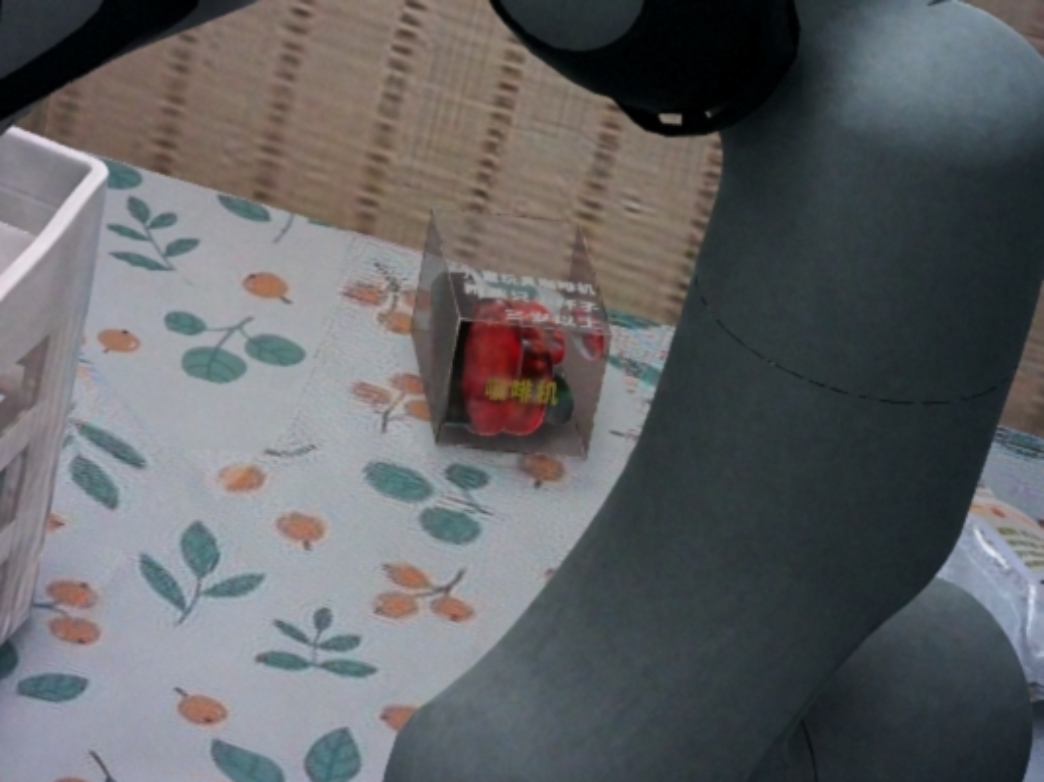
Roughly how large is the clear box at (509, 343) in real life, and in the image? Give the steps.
Real size ≈ 13.1 cm
Edges: (497, 452), (524, 215)
Size in the image = √((524 − 497)² + (452 − 215)²) = 239 px
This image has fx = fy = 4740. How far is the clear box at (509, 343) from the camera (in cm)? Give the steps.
Depth = focal length × real size ÷ size in the image = 4740 × 13.1 ÷ 239 = 259.8 cm
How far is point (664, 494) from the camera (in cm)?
154.9
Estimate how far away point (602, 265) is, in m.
2.82
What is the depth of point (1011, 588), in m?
2.35
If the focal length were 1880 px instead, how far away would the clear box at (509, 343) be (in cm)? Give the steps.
Depth = focal length × real size ÷ size in the image = 1880 × 13.1 ÷ 239 = 103.0 cm
